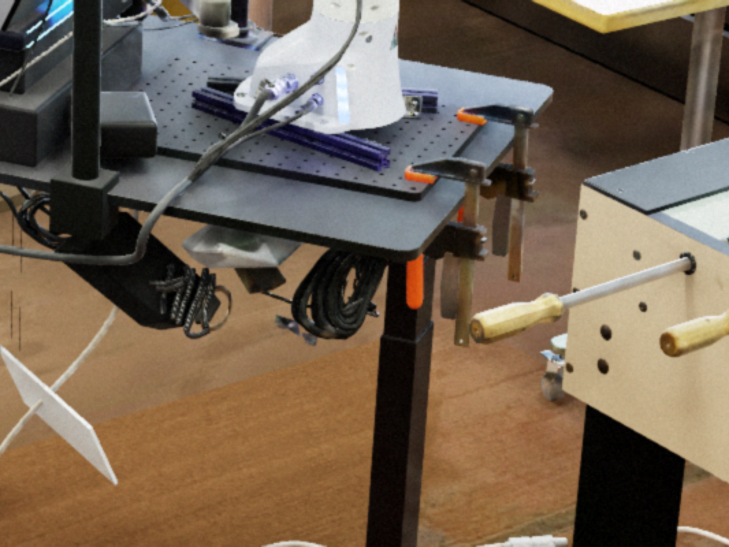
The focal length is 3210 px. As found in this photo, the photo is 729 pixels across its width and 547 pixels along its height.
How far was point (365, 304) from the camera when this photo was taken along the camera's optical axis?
4.050 meters

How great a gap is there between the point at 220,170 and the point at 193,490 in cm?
105.5

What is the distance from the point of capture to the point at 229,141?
3991mm

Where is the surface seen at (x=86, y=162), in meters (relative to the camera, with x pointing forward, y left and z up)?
(3.963, 0.343, 0.138)

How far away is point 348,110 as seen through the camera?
160.78 inches

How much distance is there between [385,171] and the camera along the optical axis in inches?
159.40

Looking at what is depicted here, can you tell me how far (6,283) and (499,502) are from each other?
1.098m

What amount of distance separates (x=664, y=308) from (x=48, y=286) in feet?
6.289

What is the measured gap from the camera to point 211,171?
4.053 metres

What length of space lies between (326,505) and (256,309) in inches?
27.77

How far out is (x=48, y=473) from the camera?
5.019 m

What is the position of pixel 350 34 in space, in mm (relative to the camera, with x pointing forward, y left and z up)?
(3988, 17, 297)

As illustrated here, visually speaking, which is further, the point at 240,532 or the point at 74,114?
the point at 240,532

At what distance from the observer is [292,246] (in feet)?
13.028

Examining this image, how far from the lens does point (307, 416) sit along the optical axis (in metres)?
5.251

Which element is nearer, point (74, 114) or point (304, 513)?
point (74, 114)

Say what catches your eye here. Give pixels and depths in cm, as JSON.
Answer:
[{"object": "board", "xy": [63, 427], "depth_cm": 430.2}, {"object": "clamp", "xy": [460, 282], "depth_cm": 407.3}, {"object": "white cable", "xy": [37, 404], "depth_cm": 431.7}, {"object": "foosball rod", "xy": [497, 324], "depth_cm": 369.9}]

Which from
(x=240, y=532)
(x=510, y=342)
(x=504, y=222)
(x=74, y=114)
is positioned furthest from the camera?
(x=510, y=342)
